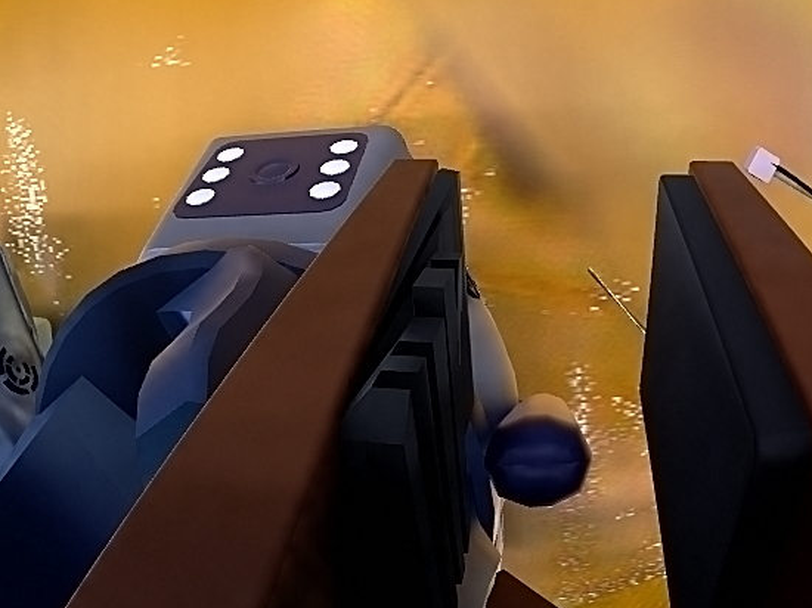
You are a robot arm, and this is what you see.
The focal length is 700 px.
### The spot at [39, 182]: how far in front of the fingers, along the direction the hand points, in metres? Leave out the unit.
0.15

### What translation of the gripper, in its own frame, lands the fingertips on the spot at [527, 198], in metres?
left: 0.01, down: 0.06 and forward: 0.16

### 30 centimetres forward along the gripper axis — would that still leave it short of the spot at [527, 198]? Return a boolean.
False

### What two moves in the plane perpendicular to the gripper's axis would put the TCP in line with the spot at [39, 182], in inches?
left: 8 and down: 2

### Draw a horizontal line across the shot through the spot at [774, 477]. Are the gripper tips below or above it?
Above

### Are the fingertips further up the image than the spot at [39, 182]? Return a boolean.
False

